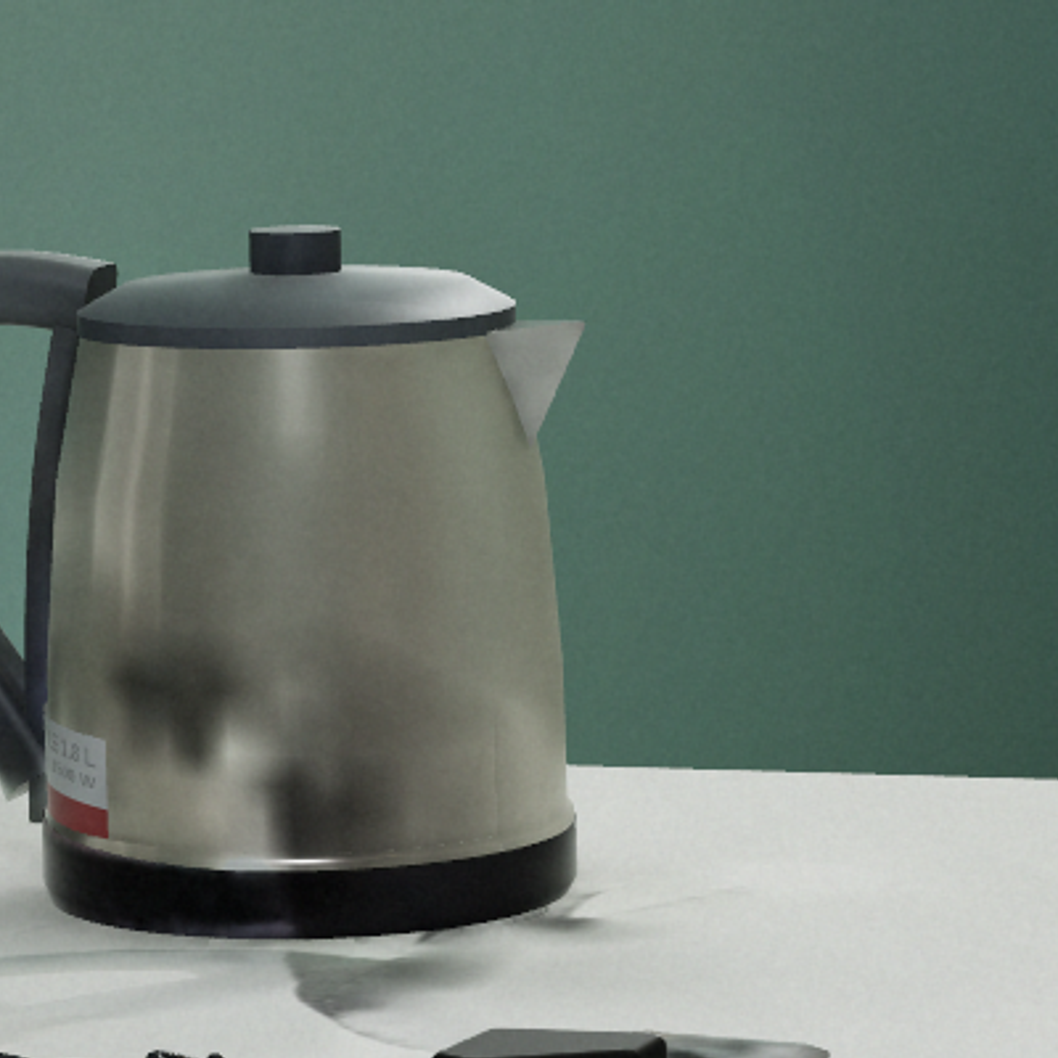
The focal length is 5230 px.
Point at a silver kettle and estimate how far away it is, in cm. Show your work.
Location: (305, 628)
Edge pixels: (203, 269), (203, 866)
Span in the image = 866 − 269 = 597 px
Real span ≈ 18.2 cm
Depth = focal length × real span / span in the image = 5230 × 18.2 / 597 = 159.4 cm
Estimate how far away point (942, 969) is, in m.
1.51
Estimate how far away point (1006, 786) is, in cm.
180.4
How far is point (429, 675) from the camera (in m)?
1.57
